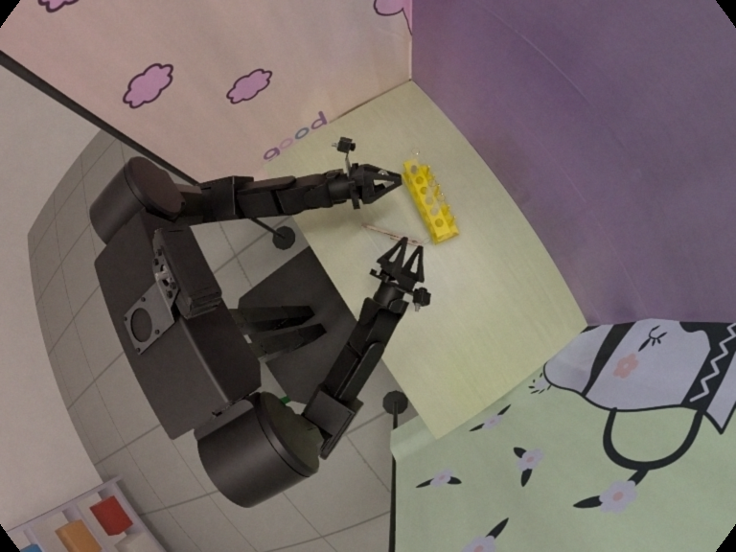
Q: Can you see whether point column 348, row 406 or point column 180, row 423 is farther from the camera? Format: JSON
A: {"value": "point column 348, row 406"}
Q: Do you think point column 192, row 264 or point column 348, row 433 is closer to the camera? Format: JSON
A: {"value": "point column 192, row 264"}
Q: In this picture, how far from the camera is point column 219, row 314 (cm)? Format: JSON
A: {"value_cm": 36.0}
Q: Need the closer of point column 228, row 429 and point column 532, row 310 to the camera. Format: JSON
A: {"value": "point column 228, row 429"}
